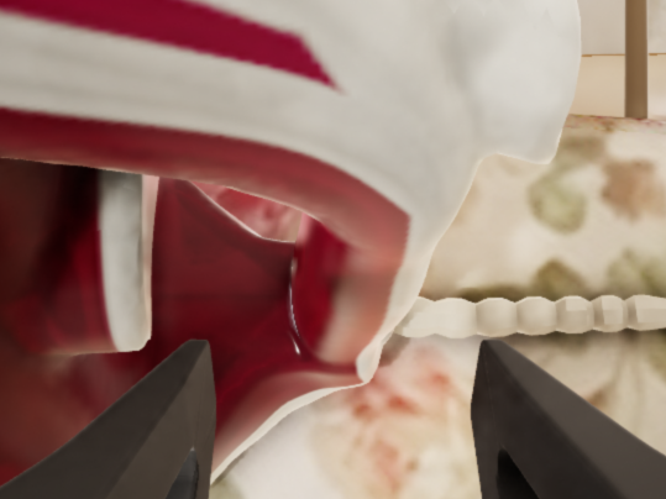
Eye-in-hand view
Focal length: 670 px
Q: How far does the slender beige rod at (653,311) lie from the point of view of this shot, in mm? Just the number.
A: 182
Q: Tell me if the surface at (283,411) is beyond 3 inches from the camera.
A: yes
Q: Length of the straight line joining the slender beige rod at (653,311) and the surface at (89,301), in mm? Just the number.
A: 150
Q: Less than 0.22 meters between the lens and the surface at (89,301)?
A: yes
